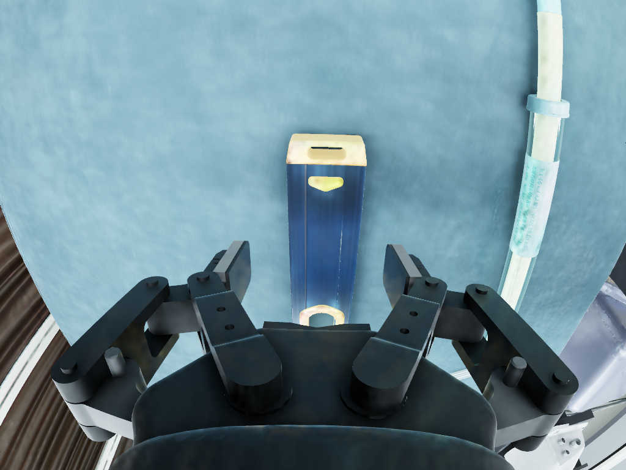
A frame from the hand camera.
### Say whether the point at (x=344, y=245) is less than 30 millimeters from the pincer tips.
No

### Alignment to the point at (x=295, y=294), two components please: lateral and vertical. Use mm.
Left by 17 millimeters and down by 62 millimeters

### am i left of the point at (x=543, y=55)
Yes

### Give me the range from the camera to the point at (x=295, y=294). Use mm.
246 millimeters

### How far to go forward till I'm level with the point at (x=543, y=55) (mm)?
36 millimeters

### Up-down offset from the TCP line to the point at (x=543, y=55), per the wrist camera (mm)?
Up by 122 millimeters

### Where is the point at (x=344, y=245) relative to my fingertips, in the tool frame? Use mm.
Right by 18 millimeters, down by 17 millimeters and forward by 62 millimeters

